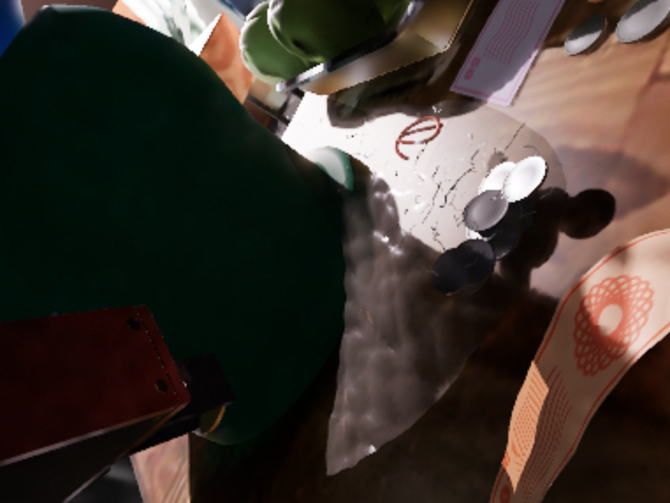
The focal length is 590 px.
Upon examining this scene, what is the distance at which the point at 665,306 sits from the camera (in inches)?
8.40

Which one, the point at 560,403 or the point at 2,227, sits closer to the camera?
the point at 560,403

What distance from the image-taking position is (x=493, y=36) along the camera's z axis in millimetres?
403

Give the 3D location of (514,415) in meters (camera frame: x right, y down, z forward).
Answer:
(0.066, 0.062, 0.227)

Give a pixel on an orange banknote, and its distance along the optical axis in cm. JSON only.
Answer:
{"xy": [560, 377], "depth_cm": 22.6}

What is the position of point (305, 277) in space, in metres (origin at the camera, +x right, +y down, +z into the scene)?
(-0.021, 0.017, 0.390)

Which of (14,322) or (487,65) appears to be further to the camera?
(487,65)

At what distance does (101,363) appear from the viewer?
0.198 meters

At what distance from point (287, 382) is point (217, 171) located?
0.141 m

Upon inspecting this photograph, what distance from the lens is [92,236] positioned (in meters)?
0.308

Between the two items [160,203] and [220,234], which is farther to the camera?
[220,234]

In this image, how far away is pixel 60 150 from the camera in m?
0.300

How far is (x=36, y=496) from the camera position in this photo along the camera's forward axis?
0.221 metres

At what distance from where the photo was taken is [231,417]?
396 millimetres

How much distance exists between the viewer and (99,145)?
1.010ft

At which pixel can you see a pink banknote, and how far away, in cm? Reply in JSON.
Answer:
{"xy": [514, 41], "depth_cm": 38.0}

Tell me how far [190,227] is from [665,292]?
23.6cm

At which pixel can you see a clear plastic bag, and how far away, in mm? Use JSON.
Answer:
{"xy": [449, 180], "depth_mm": 306}

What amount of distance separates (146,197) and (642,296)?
239 mm

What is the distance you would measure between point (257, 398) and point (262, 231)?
109 millimetres
